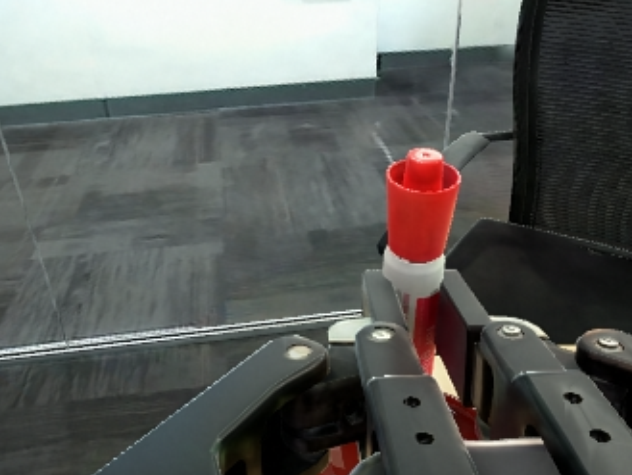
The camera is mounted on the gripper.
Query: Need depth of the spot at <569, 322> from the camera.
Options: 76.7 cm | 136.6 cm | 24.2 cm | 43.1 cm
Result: 76.7 cm
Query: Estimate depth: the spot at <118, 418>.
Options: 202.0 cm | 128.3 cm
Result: 128.3 cm
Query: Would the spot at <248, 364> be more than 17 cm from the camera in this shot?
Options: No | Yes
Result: No
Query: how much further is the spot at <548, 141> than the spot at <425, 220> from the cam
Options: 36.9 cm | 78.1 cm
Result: 78.1 cm
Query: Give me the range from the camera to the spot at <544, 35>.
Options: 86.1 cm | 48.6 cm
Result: 86.1 cm
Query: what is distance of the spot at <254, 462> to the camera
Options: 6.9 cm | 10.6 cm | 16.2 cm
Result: 10.6 cm
